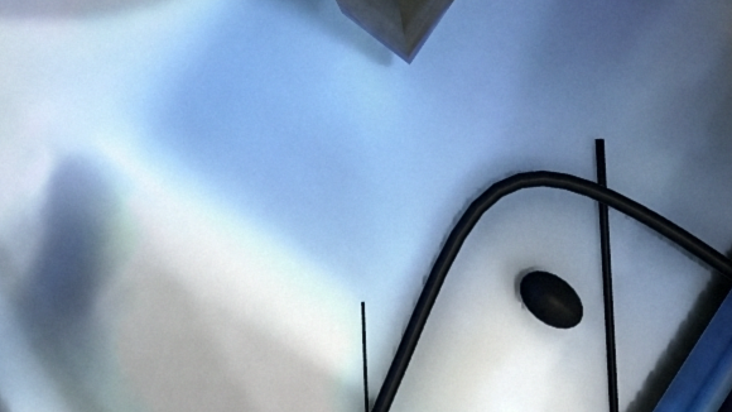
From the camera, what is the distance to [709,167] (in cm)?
24.0

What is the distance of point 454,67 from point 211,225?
77mm

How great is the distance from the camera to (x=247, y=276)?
9.51 inches

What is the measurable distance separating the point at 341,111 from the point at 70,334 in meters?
0.092

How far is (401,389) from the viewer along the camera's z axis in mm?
239

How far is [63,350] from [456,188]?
0.363ft

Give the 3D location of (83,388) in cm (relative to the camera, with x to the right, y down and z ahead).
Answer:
(-7.3, 4.7, 24.1)

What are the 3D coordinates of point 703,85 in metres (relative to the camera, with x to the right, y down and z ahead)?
(0.089, -0.032, 0.242)

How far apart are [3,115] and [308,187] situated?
0.085 meters

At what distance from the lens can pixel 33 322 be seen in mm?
242

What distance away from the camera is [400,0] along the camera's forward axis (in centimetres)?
14.5

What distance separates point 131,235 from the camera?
9.56 inches

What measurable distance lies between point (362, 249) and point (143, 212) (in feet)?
0.193

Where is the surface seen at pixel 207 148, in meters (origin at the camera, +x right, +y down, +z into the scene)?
(-0.042, -0.015, 0.244)

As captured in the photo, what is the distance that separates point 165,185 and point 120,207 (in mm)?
13

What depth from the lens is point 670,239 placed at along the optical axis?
9.07 inches

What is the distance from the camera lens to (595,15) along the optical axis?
243 mm

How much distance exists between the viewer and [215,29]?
24.5cm
